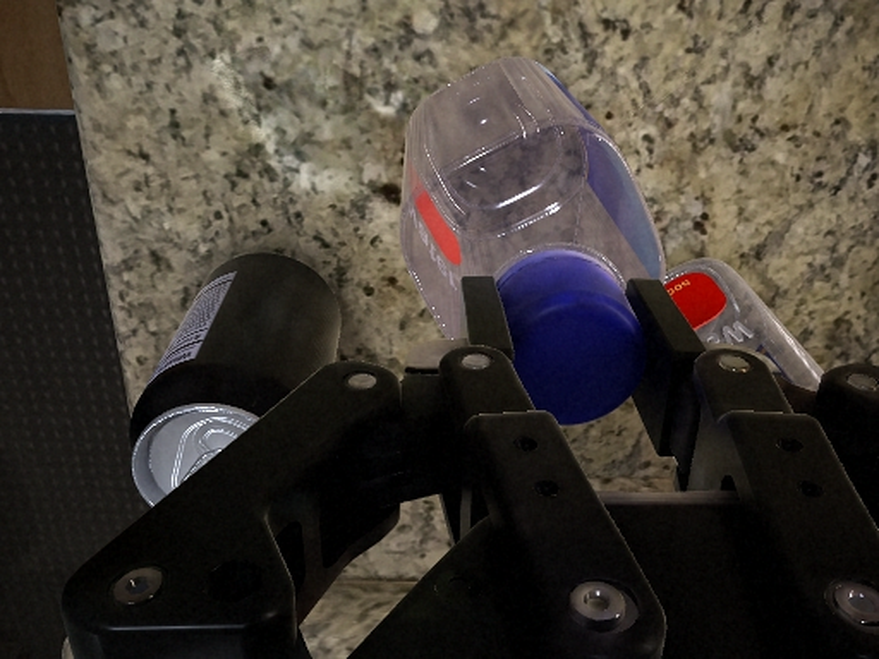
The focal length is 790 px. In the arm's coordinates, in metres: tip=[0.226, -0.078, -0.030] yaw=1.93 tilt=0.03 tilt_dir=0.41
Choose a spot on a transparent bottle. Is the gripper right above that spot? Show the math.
Transparent bottle: pixel (472, 153)
Spot straight below the gripper: (532, 254)
Gap right in the image ≈ -0.016 m
Gap up in the image ≈ 0.026 m
Image right, in the arm's axes = (cos(yaw), sin(yaw)) = (cos(1.93), sin(1.93)) = (-0.352, 0.936)
Image up, in the arm's axes = (-sin(yaw), cos(yaw)) = (-0.936, -0.352)
Move = gap right × image right + gap up × image up = -0.016 × (-0.352, 0.936) + 0.026 × (-0.936, -0.352) = (-0.019, -0.024) m
Goal = tip + move = (0.226, -0.078) + (-0.019, -0.024) = (0.207, -0.102) m
Distance to move = √((-0.019)² + (-0.024)²) = 0.031 m
Lined up (within 0.02 m)? 0.031 ≥ 0.02, so no
